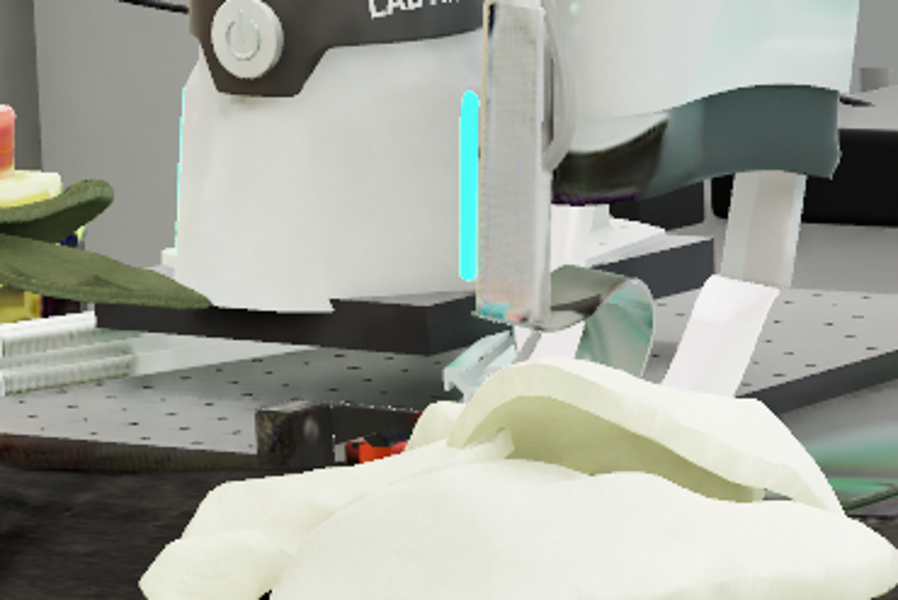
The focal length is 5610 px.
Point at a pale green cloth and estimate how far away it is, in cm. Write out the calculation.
Location: (624, 472)
Edges: (160, 554), (817, 465)
Apparent span = √((817 − 160)² + (554 − 465)²) = 663 px
Actual span ≈ 20.9 cm
Depth = focal length × actual span ÷ apparent span = 5610 × 20.9 ÷ 663 = 176.8 cm
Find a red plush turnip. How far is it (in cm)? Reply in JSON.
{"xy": [8, 256], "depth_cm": 162.1}
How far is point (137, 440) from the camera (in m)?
2.190
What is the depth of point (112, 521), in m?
1.968
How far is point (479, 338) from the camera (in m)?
2.245
